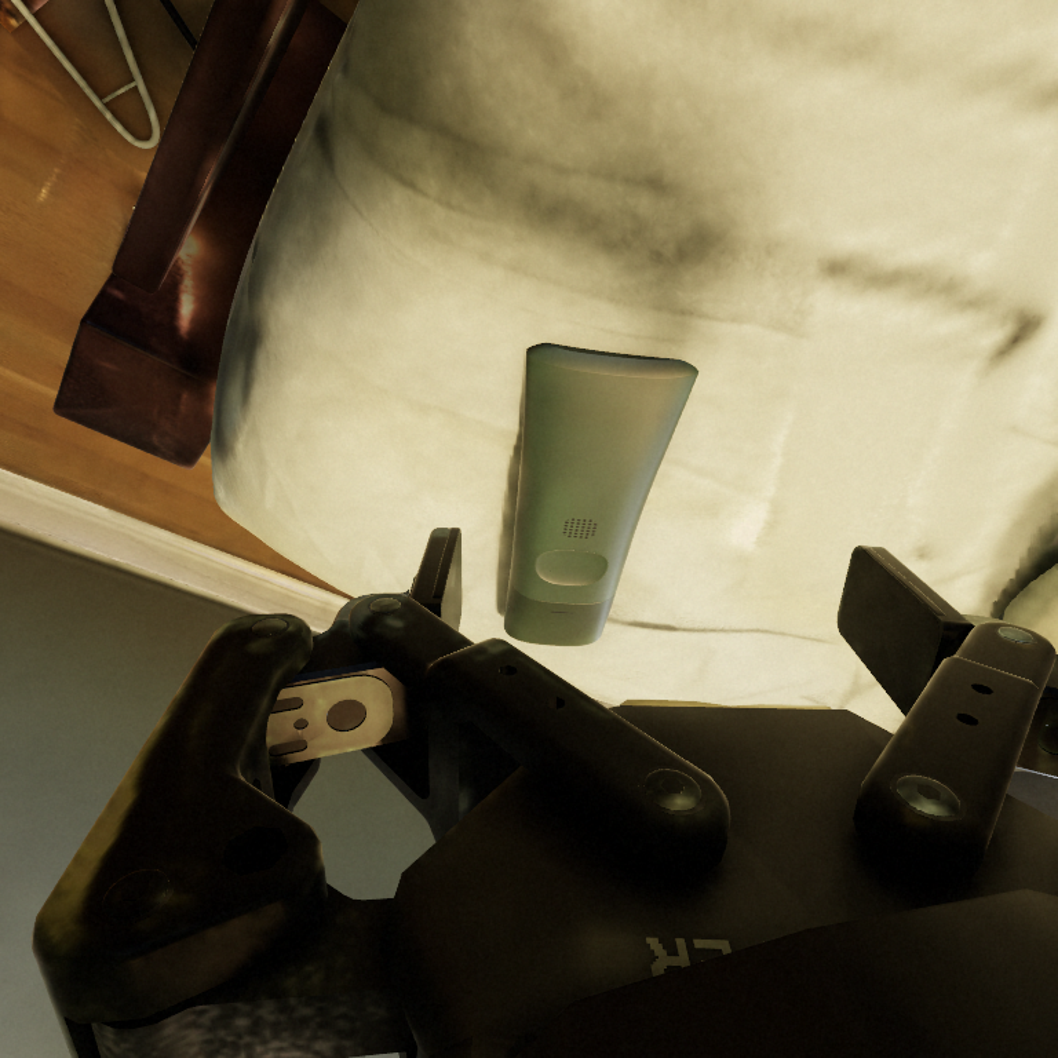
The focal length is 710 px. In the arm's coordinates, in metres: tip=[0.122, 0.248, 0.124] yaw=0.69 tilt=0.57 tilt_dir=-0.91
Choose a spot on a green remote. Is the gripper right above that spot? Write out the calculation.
Green remote: pixel (564, 547)
Where the gripper would land: (635, 378)
Error right in the image ~ -0.014 m
Error up in the image ~ -0.083 m
Image right, in the arm's axes = (cos(yaw), sin(yaw)) = (cos(0.69), sin(0.69)) = (0.771, 0.637)
Image up, in the arm's axes = (-sin(yaw), cos(yaw)) = (-0.637, 0.771)
Move = error right * image right + error up * image up = -0.014 * (0.771, 0.637) + (-0.083) * (-0.637, 0.771) = (0.042, -0.073) m
Target = tip + move = (0.122, 0.248) + (0.042, -0.073) = (0.164, 0.175) m
Length of the move = sqrt(0.042**2 + (-0.073)**2) = 0.084 m
Lined up (within 0.02 m)? 0.084 >= 0.02, so no
